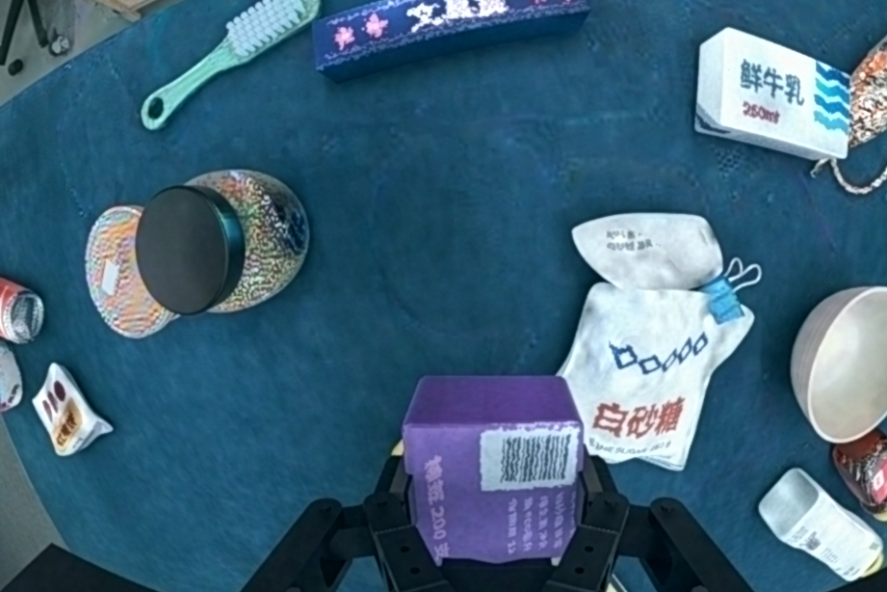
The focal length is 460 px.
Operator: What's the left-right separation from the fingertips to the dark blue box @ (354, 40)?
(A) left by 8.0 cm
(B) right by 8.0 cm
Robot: A
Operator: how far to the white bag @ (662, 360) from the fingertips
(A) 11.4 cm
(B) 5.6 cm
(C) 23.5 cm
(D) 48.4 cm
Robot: A
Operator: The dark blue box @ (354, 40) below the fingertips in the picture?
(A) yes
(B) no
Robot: B
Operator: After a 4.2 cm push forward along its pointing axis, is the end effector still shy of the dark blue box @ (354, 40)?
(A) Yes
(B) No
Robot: A
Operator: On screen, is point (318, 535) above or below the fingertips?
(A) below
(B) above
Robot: A
